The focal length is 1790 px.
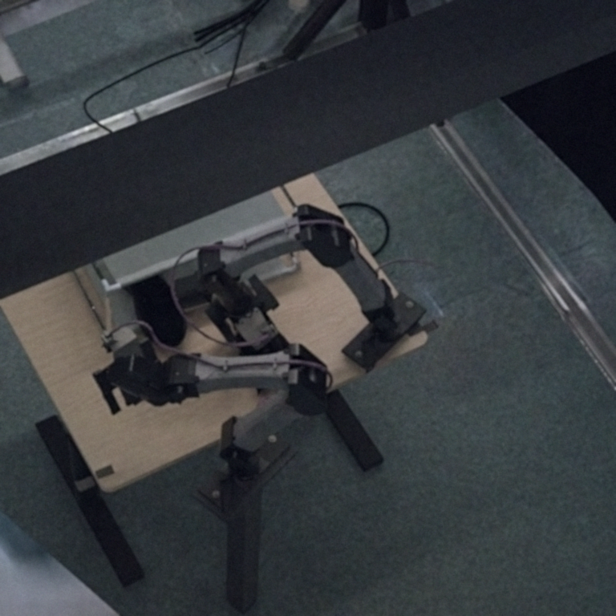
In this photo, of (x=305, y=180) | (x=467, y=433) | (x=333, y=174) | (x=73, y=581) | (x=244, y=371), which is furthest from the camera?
(x=333, y=174)

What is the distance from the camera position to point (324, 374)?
3458 millimetres

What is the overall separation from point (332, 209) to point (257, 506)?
0.74 m

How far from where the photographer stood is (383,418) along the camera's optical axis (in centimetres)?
455.3

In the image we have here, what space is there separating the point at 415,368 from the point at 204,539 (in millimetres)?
727

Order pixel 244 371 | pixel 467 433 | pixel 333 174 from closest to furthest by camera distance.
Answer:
pixel 244 371
pixel 467 433
pixel 333 174

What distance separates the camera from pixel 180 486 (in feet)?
14.52

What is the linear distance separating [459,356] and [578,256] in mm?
470

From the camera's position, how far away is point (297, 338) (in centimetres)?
394.3

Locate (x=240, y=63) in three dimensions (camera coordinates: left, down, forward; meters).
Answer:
(0.196, -0.705, 5.181)

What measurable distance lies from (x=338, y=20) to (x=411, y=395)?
1289mm

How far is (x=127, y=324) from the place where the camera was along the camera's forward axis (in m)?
3.48

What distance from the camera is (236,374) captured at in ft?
11.15

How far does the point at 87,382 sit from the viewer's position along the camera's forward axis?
3858 mm

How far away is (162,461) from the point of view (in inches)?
147.96

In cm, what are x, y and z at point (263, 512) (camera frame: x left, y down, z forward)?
(10.9, 50.0, 439.5)

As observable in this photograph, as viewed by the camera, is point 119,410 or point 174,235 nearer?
point 119,410

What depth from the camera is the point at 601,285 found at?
4.80 meters

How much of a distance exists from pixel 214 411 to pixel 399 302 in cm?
48.7

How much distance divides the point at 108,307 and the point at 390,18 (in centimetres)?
184.6

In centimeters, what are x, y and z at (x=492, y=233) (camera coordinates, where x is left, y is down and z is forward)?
(-50.1, -20.4, 488.3)

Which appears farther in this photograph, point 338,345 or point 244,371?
point 338,345

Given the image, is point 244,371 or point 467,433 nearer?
point 244,371
